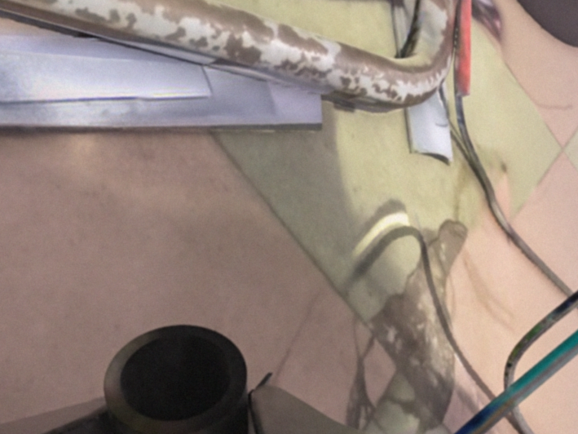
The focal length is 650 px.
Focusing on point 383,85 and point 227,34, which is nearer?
point 227,34

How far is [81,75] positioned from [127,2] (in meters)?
0.04

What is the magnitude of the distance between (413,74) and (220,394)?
0.33 metres

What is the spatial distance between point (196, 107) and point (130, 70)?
0.117 feet

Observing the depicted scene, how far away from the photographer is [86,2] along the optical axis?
10.48 inches

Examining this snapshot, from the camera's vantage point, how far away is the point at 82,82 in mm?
276

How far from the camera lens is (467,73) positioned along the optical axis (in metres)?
0.42

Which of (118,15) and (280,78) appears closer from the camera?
(118,15)

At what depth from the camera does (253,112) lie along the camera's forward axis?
1.097 feet

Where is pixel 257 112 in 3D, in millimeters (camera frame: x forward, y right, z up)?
(336, -17, 54)

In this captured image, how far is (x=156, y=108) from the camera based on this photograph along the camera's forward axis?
0.30 meters

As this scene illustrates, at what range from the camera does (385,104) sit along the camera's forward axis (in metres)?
0.39

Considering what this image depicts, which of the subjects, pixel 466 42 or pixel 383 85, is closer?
pixel 383 85

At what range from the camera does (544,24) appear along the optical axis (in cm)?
59.6

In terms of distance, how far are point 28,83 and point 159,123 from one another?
0.195 ft

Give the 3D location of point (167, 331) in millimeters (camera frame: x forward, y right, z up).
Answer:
(87, -16, -15)

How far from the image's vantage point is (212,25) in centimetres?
30.3
